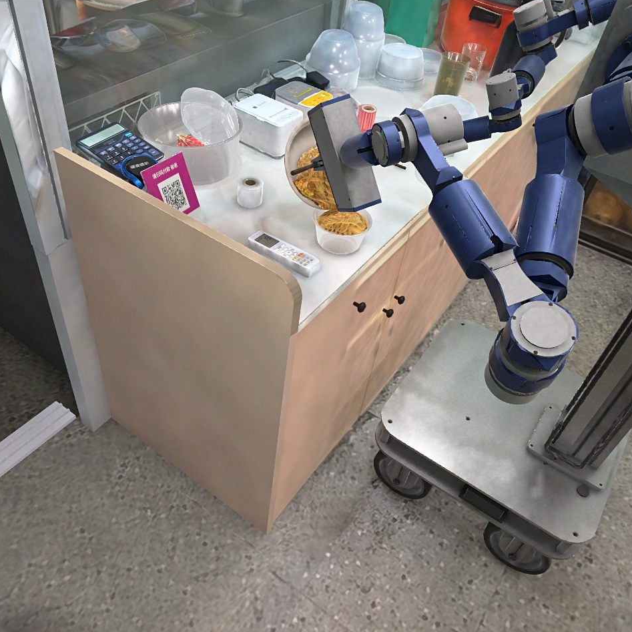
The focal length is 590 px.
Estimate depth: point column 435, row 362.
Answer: 1.66 m.
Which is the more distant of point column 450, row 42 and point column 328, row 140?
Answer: Point column 450, row 42.
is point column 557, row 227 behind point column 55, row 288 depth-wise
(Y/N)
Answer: N.
